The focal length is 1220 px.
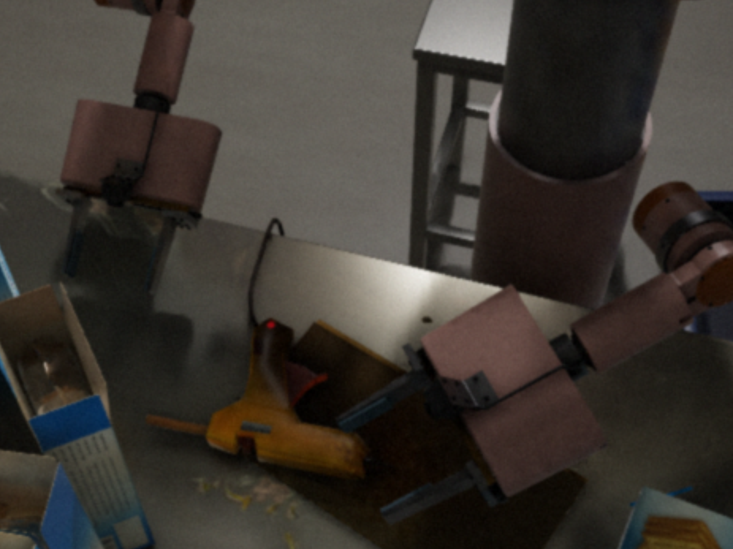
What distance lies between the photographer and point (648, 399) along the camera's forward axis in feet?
3.98

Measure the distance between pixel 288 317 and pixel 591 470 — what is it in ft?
1.12

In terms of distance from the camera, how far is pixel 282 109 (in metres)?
2.52

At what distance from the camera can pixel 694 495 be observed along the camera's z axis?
1.15 m

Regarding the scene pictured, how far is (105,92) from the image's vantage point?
255.4 cm

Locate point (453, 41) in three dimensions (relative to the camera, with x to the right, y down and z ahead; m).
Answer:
(0.121, -0.327, 1.796)

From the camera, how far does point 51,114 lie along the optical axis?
2.52m

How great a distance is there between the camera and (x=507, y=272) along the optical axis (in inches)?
59.50

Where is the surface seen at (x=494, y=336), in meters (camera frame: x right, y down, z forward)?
(0.096, 0.047, 0.933)

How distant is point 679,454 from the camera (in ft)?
3.87

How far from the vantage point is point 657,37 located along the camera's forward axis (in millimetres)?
1216

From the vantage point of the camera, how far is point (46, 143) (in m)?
2.48

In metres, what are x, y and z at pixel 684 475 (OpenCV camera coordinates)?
(0.299, 0.191, 1.167)
